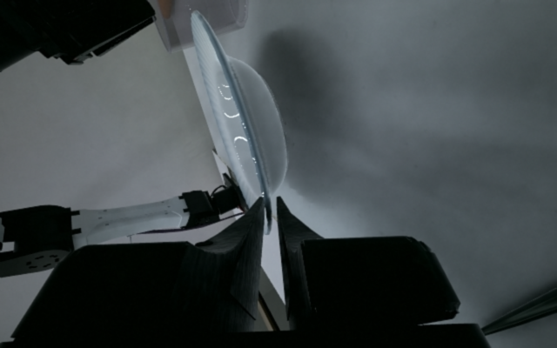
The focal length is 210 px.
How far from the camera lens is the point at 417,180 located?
0.13 metres

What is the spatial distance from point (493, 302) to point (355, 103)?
141 millimetres

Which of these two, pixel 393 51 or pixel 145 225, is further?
pixel 145 225

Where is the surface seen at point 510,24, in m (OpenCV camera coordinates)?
(0.083, -0.054, 0.074)

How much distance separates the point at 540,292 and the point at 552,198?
4.9 centimetres

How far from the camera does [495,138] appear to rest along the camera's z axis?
0.291ft

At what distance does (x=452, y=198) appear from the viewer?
0.11 meters

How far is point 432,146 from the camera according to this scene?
0.365 ft

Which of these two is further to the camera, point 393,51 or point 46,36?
point 46,36

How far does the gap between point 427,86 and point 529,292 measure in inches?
4.34

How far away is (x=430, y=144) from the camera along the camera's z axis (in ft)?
0.37

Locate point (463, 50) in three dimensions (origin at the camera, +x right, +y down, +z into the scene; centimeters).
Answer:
(7.8, -5.2, 8.7)

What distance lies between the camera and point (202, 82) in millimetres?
527

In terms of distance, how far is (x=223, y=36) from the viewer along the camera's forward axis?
30.2 centimetres

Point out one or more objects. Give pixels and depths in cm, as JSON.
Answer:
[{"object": "white plate", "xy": [260, 168], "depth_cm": 10.8}]

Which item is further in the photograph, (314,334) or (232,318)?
(232,318)

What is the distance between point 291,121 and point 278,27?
8.6 cm

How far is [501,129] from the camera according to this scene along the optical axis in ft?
0.28
